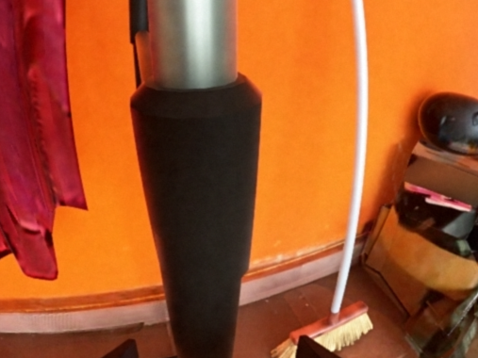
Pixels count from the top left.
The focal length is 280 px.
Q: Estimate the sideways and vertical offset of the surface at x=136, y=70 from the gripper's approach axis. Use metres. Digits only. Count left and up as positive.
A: [0.085, 0.153]
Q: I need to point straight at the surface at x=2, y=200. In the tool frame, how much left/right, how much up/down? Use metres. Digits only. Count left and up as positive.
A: [0.251, 0.011]
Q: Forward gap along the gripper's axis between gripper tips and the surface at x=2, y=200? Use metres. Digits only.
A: 0.168
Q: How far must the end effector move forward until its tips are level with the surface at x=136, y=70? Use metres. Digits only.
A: 0.207
